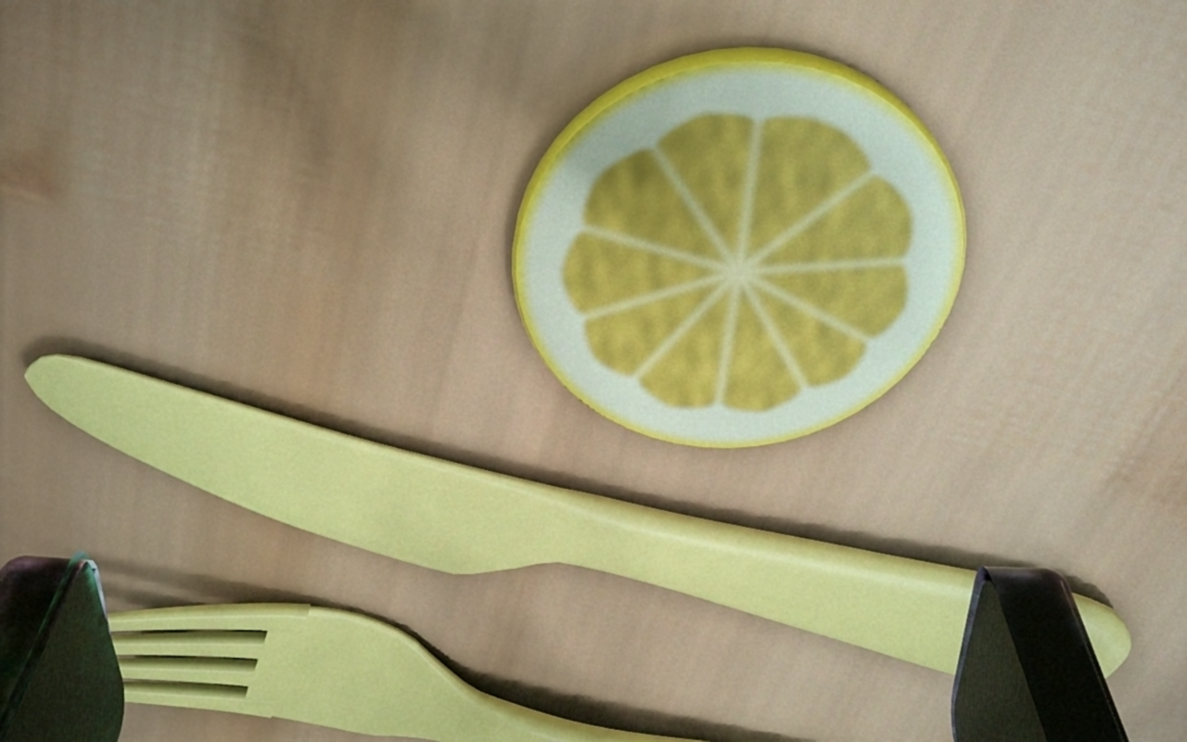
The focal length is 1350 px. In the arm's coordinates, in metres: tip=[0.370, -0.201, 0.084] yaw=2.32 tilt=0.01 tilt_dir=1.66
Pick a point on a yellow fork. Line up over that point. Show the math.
Yellow fork: pixel (346, 650)
Going straight down, the gripper lands at: (558, 306)
Error right in the picture ≈ -0.035 m
Error up in the picture ≈ -0.066 m
Picture right, in the arm's axes = (cos(yaw), sin(yaw)) = (cos(2.32), sin(2.32)) = (-0.681, 0.732)
Picture up, in the arm's axes = (-sin(yaw), cos(yaw)) = (-0.732, -0.681)
Move = error right * picture right + error up * picture up = -0.035 * (-0.681, 0.732) + (-0.066) * (-0.732, -0.681) = (0.072, 0.019) m
Goal = tip + move = (0.370, -0.201) + (0.072, 0.019) = (0.442, -0.182) m
Distance to move = sqrt(0.072^2 + 0.019^2) = 0.074 m
Lined up already (within 0.02 m)? 0.074 >= 0.02, so no
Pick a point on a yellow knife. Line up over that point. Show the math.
Yellow knife: pixel (274, 464)
Going straight down, the gripper lands at: (558, 306)
Error right in the picture ≈ -0.041 m
Error up in the picture ≈ -0.026 m
Picture right, in the arm's axes = (cos(yaw), sin(yaw)) = (cos(2.32), sin(2.32)) = (-0.681, 0.732)
Picture up, in the arm's axes = (-sin(yaw), cos(yaw)) = (-0.732, -0.681)
Move = error right * picture right + error up * picture up = -0.041 * (-0.681, 0.732) + (-0.026) * (-0.732, -0.681) = (0.047, -0.012) m
Goal = tip + move = (0.370, -0.201) + (0.047, -0.012) = (0.417, -0.213) m
Distance to move = sqrt(0.047^2 + (-0.012)^2) = 0.049 m
Lined up already (within 0.02 m)? 0.049 >= 0.02, so no
